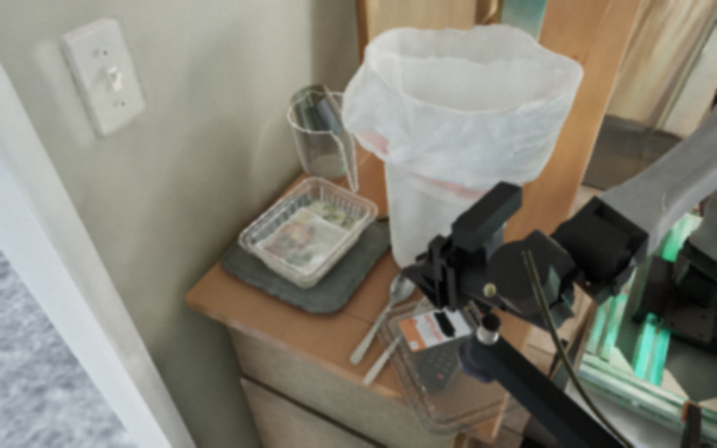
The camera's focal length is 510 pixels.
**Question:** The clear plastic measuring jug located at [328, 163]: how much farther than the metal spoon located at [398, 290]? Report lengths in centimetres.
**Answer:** 14.9cm.

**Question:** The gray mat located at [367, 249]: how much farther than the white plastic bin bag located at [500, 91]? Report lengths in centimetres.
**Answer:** 12.3cm.

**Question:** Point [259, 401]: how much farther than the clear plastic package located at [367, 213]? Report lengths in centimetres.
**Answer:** 22.4cm.

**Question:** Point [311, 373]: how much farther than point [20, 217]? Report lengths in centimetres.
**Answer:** 29.9cm.

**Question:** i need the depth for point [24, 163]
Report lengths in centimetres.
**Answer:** 47.9cm.

